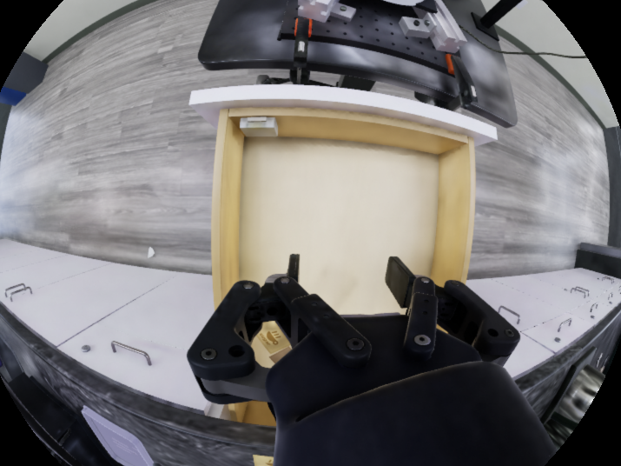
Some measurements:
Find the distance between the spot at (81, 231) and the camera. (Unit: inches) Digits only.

38.9

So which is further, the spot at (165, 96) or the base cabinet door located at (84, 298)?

spot at (165, 96)

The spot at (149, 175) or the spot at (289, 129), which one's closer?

spot at (289, 129)

